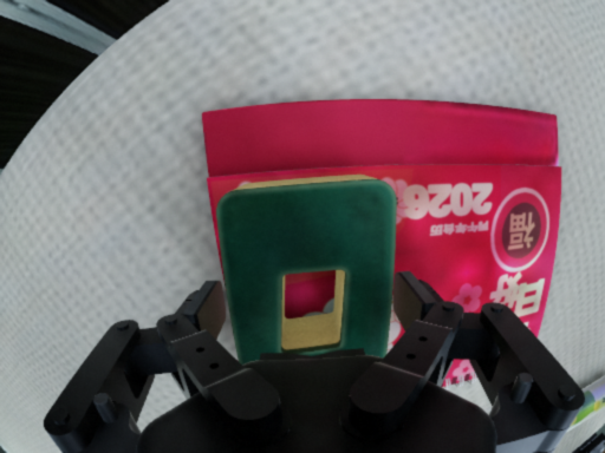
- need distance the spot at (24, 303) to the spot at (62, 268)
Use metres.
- About 0.075 metres apart.
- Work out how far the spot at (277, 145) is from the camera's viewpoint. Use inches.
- Its depth is about 5.6 inches.
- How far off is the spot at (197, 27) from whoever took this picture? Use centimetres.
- Roughly 13.3 centimetres.
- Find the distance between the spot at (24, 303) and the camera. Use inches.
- 6.8 inches from the camera.
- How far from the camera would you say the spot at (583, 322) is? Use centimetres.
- The spot at (583, 322) sits about 18.2 centimetres away.
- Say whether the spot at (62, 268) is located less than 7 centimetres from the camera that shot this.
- No.
